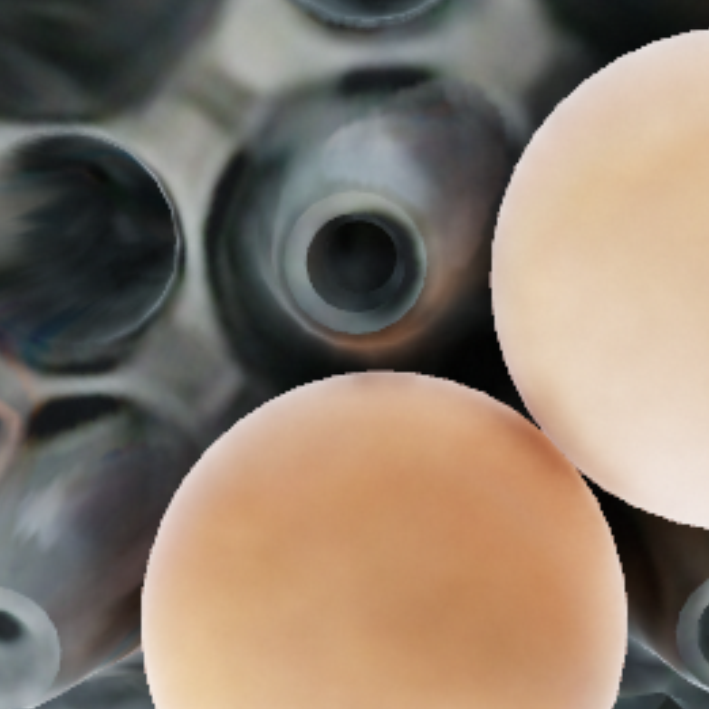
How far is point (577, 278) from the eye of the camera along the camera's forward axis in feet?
0.27

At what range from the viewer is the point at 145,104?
12.5 cm

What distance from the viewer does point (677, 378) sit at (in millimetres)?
78

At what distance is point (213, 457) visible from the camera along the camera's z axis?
97 millimetres

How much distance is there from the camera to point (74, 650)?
0.353 ft

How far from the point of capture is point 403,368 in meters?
0.12

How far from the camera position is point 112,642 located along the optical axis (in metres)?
0.12

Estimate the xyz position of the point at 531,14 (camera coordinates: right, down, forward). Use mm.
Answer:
(17, -33, 121)

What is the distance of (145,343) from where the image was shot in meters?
0.13

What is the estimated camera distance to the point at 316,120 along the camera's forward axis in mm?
119
